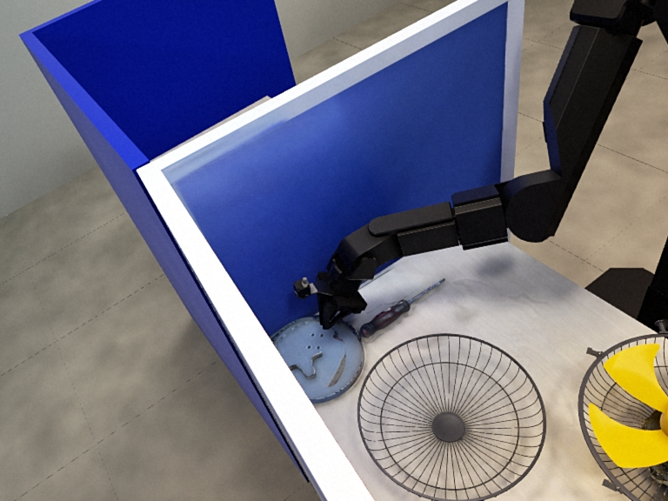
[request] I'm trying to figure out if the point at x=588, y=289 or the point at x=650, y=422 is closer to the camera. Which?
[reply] The point at x=650, y=422.
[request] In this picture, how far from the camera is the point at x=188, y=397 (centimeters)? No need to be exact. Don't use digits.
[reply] One hundred ninety-five centimetres.
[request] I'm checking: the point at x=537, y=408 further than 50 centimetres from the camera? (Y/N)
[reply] Y.
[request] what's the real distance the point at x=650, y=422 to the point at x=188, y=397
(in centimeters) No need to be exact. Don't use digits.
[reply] One hundred fifty-four centimetres.
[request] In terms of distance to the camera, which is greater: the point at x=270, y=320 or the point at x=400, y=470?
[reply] The point at x=270, y=320.
